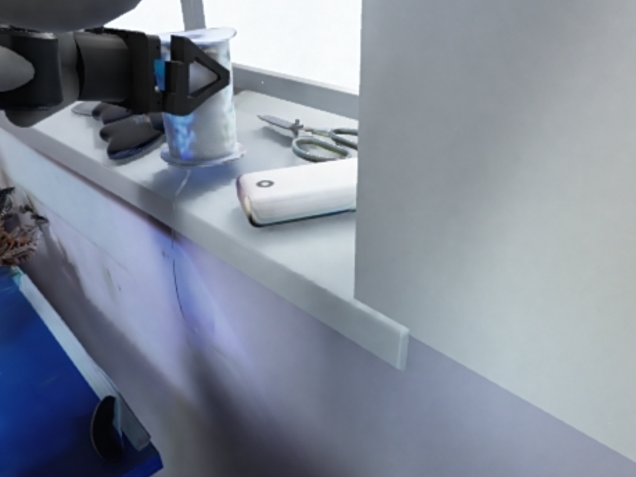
Need to know the nearer one: the grey scissors at (301, 139) or the white power bank at (266, 210).
the white power bank
For this image, is pixel (430, 161) less than 5 inches away from the camera?
nope
Find which of pixel (541, 38) and pixel (409, 246) lies farther from the camera.
pixel (409, 246)
how far is pixel (409, 246) from the white power bank at (266, 210) in real life
6.8 inches
Tell me the distance from the viewpoint to pixel (322, 93).
30.6 inches
Report the depth value at pixel (117, 135).
25.5 inches
what is distance of pixel (523, 122) to the camera
9.2 inches
